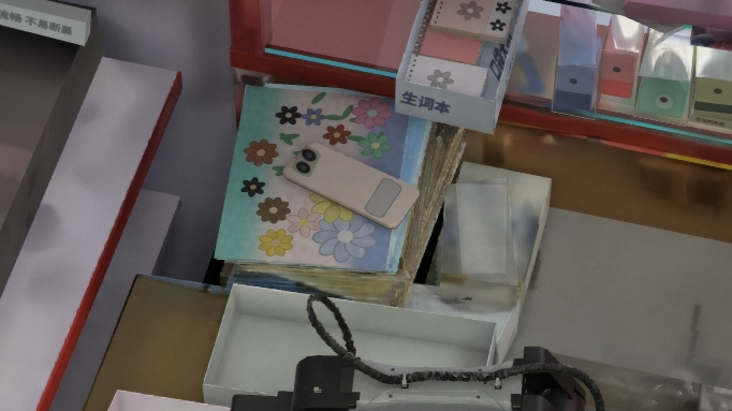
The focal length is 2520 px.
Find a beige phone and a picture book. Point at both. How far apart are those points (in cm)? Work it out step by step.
Beige phone: pixel (324, 162), depth: about 316.5 cm
Picture book: pixel (369, 138), depth: about 320.0 cm
Difference in the image plane: about 6.4 cm
Depth difference = 320.0 - 316.5 = 3.5 cm
Total distance = sqrt(difference in the image plane^2 + depth difference^2) = sqrt(6.4^2 + 3.5^2) = 7.3 cm
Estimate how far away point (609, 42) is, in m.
3.096
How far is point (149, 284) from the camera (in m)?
3.165
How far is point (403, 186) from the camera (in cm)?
314.5
